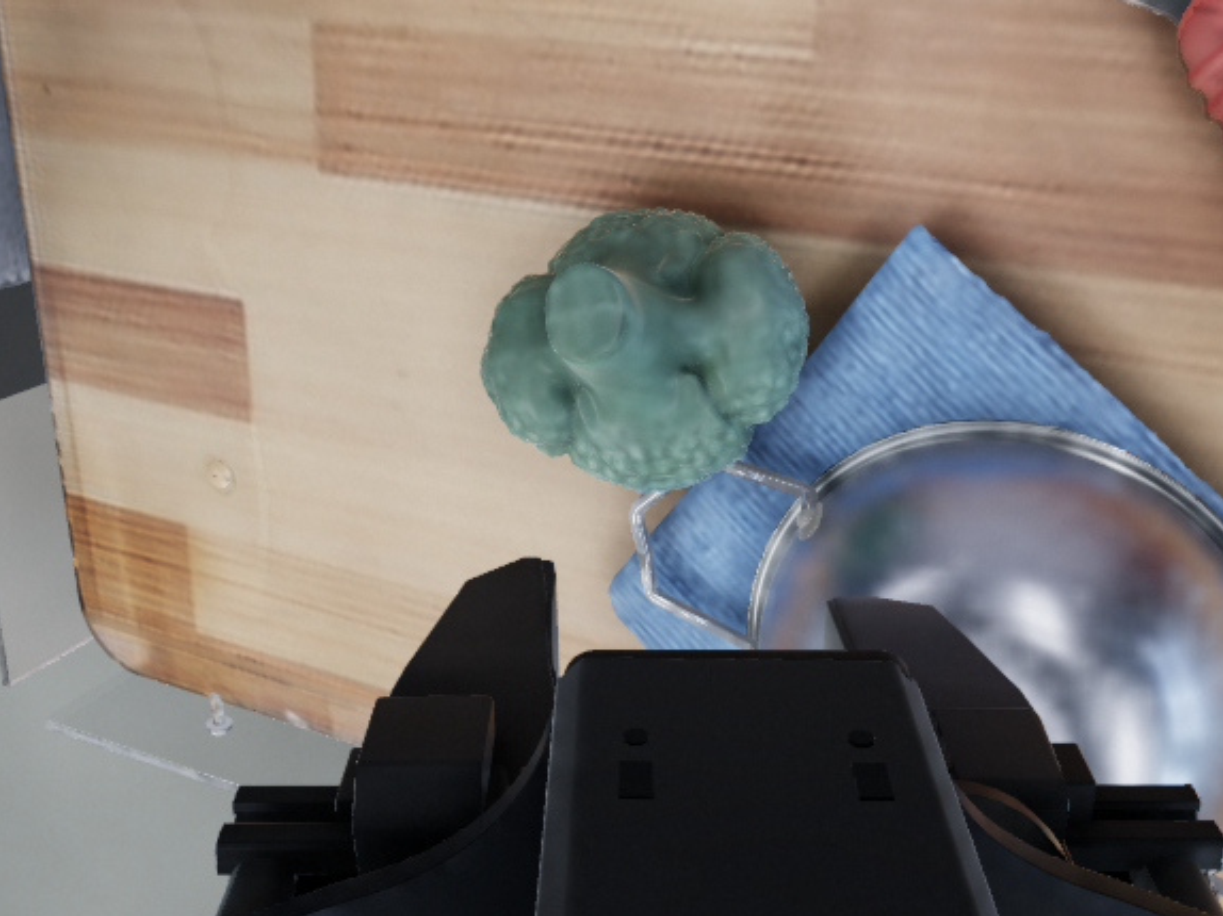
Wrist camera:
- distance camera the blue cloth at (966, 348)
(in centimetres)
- Around 23.5 cm.
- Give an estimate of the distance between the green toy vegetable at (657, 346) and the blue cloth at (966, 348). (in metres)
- About 0.052 m.
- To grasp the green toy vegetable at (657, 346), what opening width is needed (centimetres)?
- My estimate is 5.2 cm.
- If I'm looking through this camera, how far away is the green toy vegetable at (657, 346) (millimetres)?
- About 228 mm.
